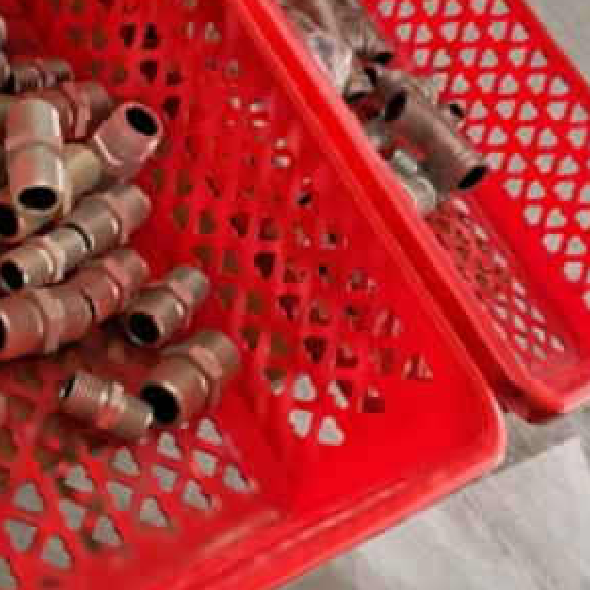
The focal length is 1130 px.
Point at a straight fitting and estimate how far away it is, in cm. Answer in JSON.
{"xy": [43, 184], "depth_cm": 39.9}
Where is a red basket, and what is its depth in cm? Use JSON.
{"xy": [434, 456], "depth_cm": 39.4}
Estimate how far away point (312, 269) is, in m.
0.432
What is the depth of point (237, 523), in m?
0.415
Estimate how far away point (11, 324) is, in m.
0.380
